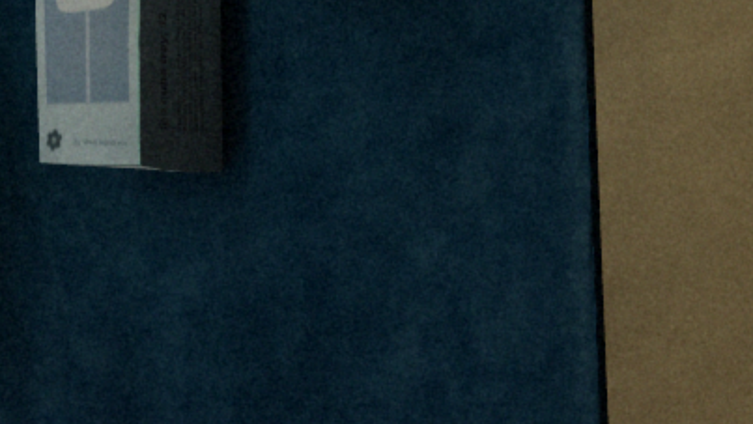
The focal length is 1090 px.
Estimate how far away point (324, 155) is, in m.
0.594
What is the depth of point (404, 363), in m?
0.581
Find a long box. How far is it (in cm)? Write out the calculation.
Location: (137, 86)
Edge pixels: (35, 24), (220, 22)
Size in the image = sqrt((220 - 35)**2 + (24 - 22)**2) = 185 px
True size ~ 9.6 cm
Distance = focal length * true size / size in the image = 1090 * 9.6 / 185 = 56.6 cm
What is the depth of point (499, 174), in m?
0.551
